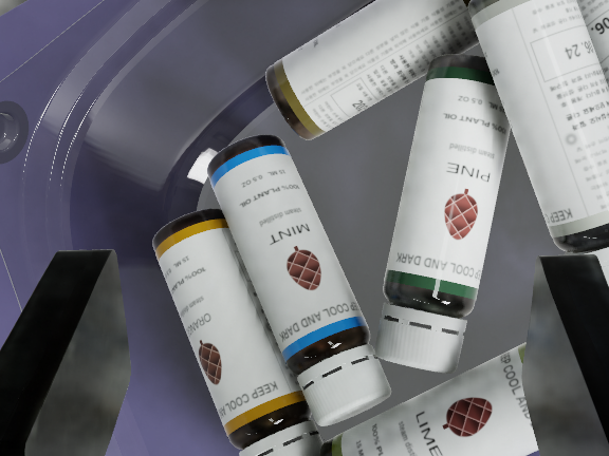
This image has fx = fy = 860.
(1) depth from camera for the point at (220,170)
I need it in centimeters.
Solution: About 23.5 centimeters.
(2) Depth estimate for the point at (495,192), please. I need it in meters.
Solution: It's 0.214 meters away.
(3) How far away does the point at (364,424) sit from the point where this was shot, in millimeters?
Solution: Maybe 215 millimeters.
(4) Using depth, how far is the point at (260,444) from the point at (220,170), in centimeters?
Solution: Roughly 7.3 centimeters in a straight line.
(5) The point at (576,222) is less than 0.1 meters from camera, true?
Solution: No.
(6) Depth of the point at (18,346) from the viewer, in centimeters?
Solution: About 9.4 centimeters.
